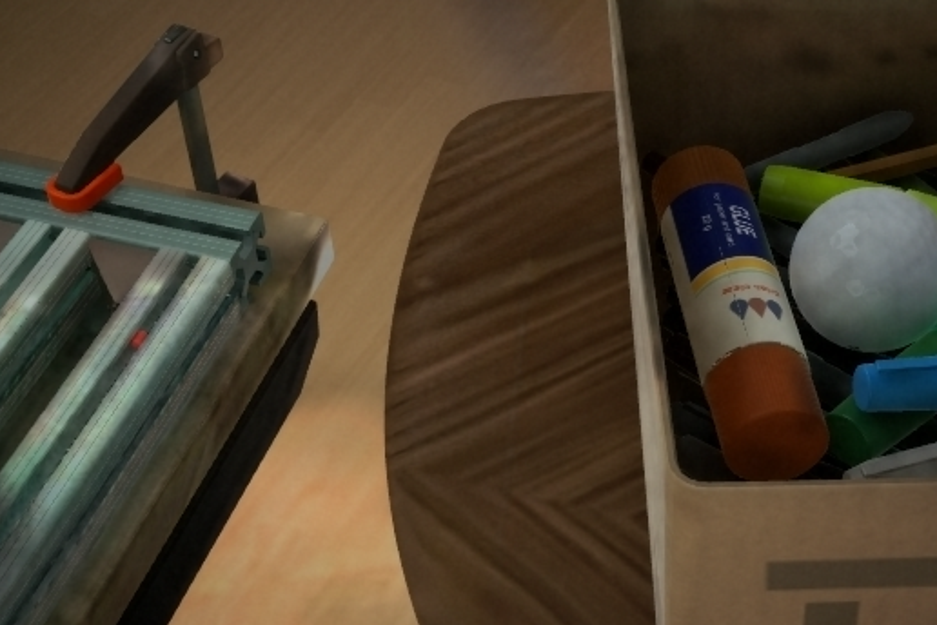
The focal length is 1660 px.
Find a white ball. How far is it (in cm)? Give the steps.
Pixel: (897, 284)
Endpoints: (874, 187), (874, 352)
Span in the image = 352 - 187 = 165 px
Actual span ≈ 4.2 cm
Depth = focal length · actual span / span in the image = 1660 · 4.2 / 165 = 42.3 cm
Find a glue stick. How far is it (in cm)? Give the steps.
Pixel: (725, 329)
Endpoints: (686, 329), (788, 298)
Span in the image = √((788 - 686)² + (329 - 298)²) = 107 px
Actual span ≈ 2.7 cm
Depth = focal length · actual span / span in the image = 1660 · 2.7 / 107 = 41.9 cm
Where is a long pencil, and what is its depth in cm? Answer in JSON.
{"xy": [912, 158], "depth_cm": 47.5}
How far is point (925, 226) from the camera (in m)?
0.413
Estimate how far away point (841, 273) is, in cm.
41.1
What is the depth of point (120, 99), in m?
0.823
